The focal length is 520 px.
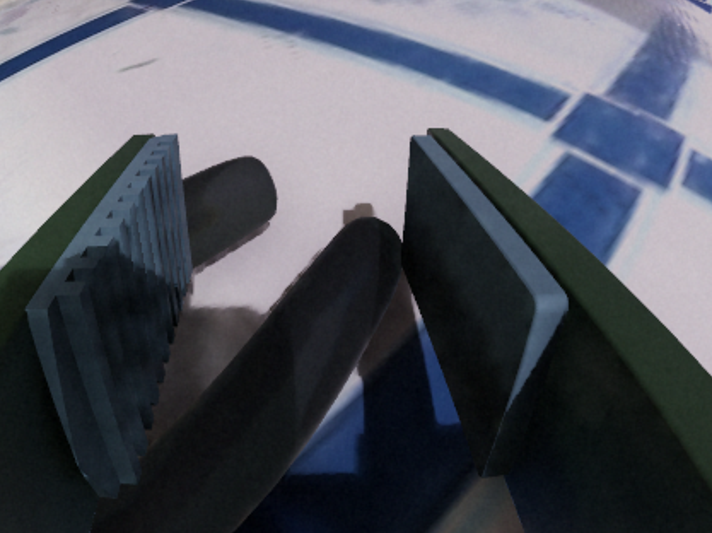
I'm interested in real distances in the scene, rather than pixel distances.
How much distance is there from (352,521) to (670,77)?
0.636 ft

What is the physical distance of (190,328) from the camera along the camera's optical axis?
95 mm

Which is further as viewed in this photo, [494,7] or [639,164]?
[494,7]

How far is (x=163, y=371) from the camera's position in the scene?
0.062 metres

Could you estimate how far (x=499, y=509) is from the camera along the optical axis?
2.84 inches

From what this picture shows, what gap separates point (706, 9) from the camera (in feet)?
0.807

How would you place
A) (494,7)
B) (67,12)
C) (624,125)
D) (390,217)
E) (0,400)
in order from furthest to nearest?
1. (67,12)
2. (494,7)
3. (624,125)
4. (390,217)
5. (0,400)

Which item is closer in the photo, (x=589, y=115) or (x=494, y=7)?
(x=589, y=115)

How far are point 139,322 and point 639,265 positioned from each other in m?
0.102

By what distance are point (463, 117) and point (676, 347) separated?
0.123 metres

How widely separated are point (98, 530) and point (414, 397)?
5.4cm

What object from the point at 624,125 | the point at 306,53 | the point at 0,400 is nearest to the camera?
the point at 0,400

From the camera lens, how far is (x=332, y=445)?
0.080m

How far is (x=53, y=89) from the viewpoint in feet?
0.552

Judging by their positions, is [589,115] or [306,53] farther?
[306,53]

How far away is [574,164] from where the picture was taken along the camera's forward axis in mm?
130

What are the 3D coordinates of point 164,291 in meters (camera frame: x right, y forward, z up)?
(-0.025, 0.065, -0.003)

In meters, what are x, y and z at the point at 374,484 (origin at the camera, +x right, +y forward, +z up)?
(0.003, 0.075, -0.033)

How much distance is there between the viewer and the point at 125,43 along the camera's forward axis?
0.194 metres

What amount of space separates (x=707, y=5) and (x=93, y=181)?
0.358m

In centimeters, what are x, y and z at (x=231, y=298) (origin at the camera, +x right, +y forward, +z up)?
(-2.4, 10.0, -0.6)

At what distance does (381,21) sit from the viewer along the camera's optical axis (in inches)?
7.81

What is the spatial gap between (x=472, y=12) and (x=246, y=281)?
0.560ft
